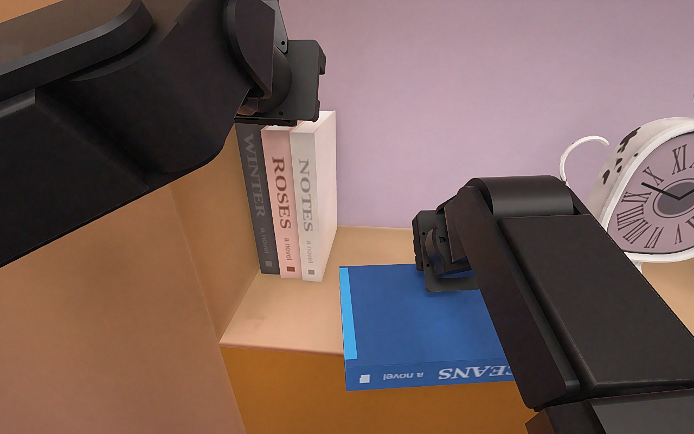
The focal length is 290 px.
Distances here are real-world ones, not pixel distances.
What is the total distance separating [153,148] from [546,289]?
217 mm

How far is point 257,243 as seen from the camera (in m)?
0.45

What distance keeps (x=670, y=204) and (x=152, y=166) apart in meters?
0.54

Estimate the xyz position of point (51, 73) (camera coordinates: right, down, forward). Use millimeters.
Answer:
(-112, -54, 111)

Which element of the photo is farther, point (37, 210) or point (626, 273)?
point (626, 273)

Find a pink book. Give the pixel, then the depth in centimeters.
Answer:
(276, 134), 36.1 centimeters

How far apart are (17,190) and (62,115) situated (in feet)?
0.13

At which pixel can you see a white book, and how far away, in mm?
[314, 212], 405 mm

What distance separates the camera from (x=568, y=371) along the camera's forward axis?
135mm

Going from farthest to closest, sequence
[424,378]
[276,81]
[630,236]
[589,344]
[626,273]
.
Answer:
[630,236] → [424,378] → [276,81] → [626,273] → [589,344]

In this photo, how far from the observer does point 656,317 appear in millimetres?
145

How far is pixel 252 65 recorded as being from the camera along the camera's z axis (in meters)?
0.18

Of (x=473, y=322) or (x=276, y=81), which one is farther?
(x=473, y=322)

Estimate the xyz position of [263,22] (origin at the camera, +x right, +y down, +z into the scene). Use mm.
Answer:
(-52, -121, 183)

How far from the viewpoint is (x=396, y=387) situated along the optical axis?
0.32 m

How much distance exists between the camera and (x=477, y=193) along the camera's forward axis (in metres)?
0.22

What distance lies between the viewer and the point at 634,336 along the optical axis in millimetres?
139

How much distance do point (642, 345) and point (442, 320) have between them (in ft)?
0.72

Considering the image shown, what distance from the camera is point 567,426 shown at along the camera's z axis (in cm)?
12.2
